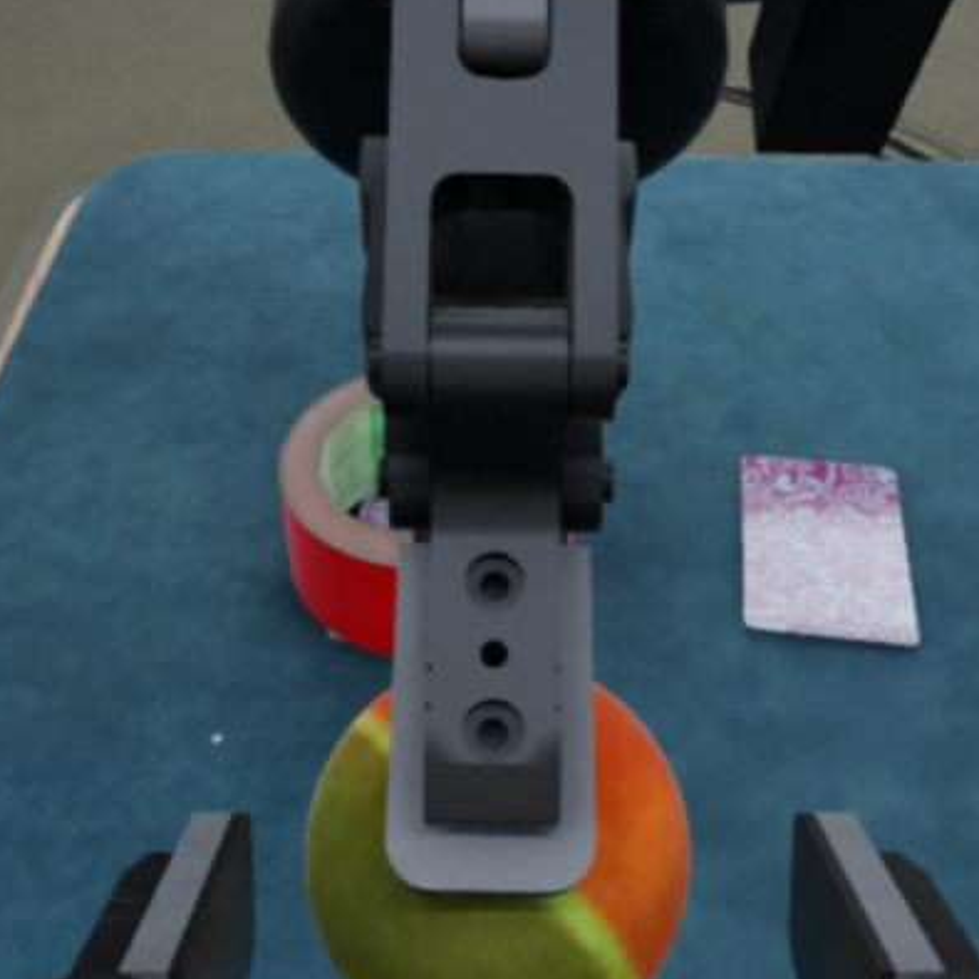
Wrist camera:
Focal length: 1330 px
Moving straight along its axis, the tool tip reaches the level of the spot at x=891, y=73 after 4 inches.
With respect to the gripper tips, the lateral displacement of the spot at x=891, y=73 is 3 inches to the right.
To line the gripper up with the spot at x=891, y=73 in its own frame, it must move 4 inches up.
